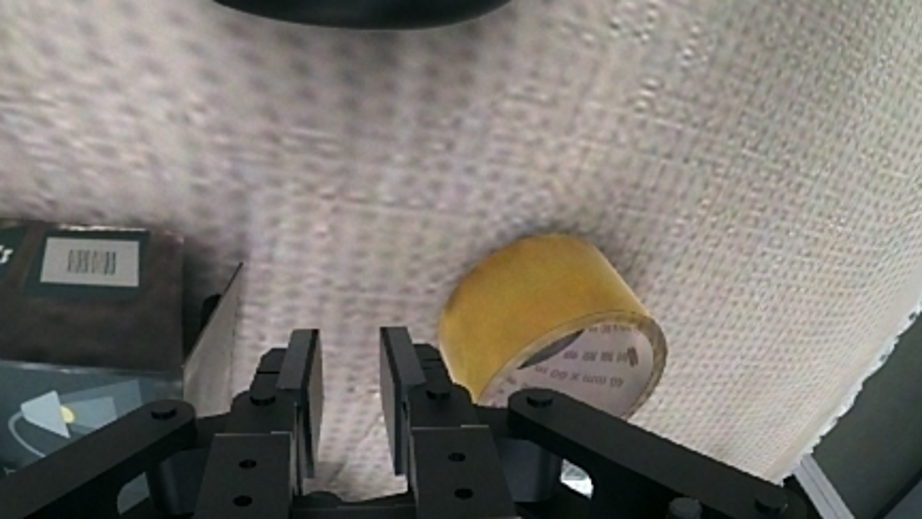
Please estimate how far point (854,41) lies ahead of the gripper tips along its pointing axis.
Answer:
0.096 m.
Going by the picture from the wrist, should the gripper shift up or shift down to point at point (854,41)?
Answer:
Up.
alignment move for point (402,37)?
Answer:
Right: 0.018 m, up: 0.089 m.
With respect to the gripper, is point (854,41) located on the left or on the right?
Answer:
Right.
